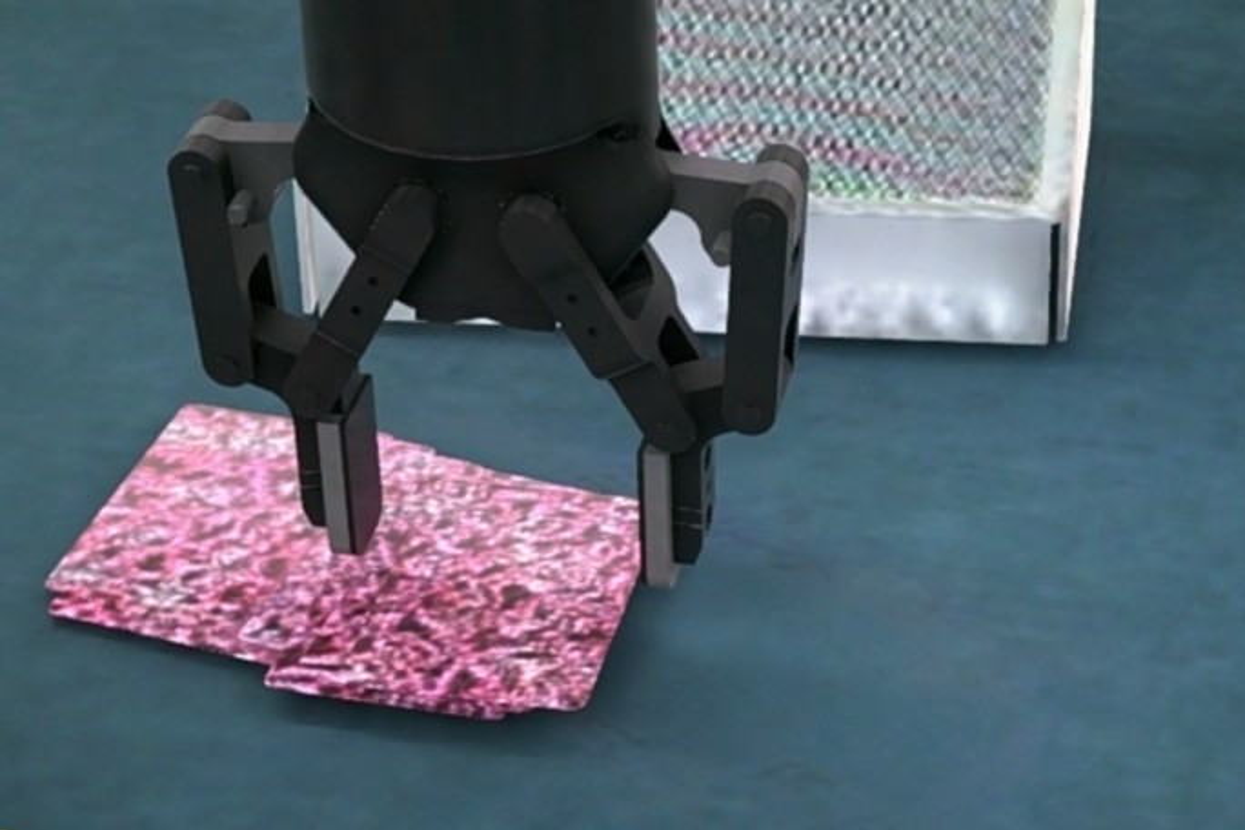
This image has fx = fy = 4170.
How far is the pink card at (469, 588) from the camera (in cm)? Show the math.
Actual size ≈ 5.6 cm
Endpoints: (386, 579), (624, 606)
Size in the image = √((624 - 386)² + (606 - 579)²) = 240 px
Distance from the camera = focal length · actual size / size in the image = 4170 · 5.6 / 240 = 97.3 cm
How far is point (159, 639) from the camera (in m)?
0.97
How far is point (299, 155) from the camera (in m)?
0.89
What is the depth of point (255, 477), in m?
1.02
